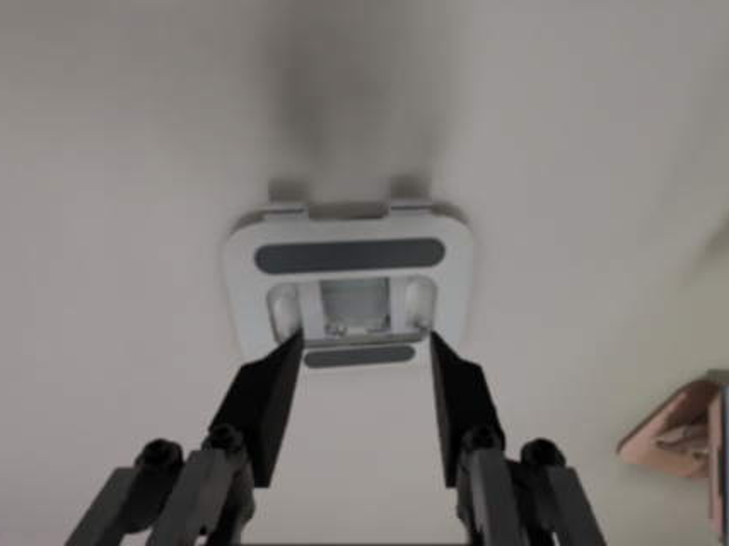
The picture puts the white tablet stand at column 374, row 268 at a depth of 10.2 inches.
From the lens, point column 347, row 261 is about 10.0 inches away.
The estimated depth of point column 391, row 285 from the camera is 10.7 inches.
The camera sees point column 724, row 459 at a depth of 12.4 inches.
From the viewpoint of this photo, point column 366, row 222 is 9.5 inches away.
